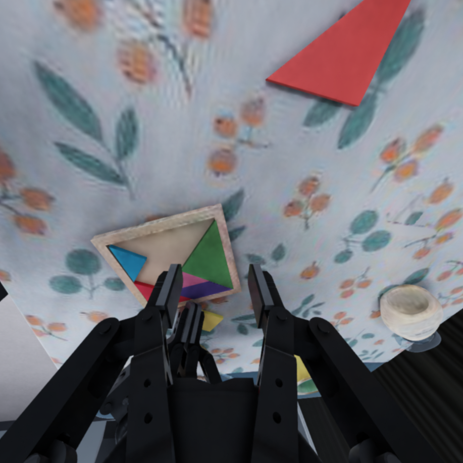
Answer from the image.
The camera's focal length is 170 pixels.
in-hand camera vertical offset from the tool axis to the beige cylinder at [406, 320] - down by 126 mm
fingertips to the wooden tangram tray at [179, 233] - left by 34 mm / up by 12 mm / forward by 43 mm
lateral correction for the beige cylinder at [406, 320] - right by 258 mm
